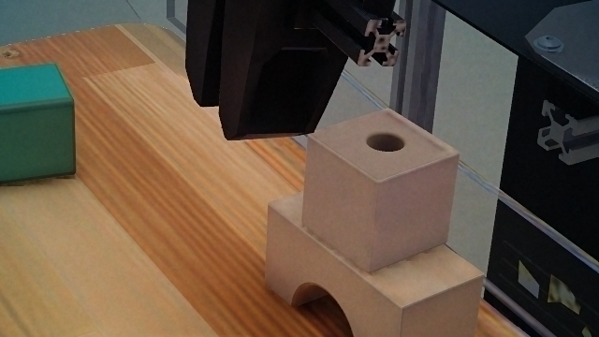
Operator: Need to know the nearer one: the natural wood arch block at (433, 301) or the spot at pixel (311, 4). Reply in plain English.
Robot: Should be the spot at pixel (311, 4).
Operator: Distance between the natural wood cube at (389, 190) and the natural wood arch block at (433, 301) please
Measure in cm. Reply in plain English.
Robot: Approximately 3.2 centimeters.
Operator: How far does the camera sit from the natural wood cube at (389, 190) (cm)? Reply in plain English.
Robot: 36.4 centimeters from the camera.
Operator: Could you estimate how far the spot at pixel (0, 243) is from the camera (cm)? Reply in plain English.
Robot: The spot at pixel (0, 243) sits about 43.0 centimeters away.
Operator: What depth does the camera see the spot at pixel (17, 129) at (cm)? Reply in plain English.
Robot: Around 44.9 centimeters.
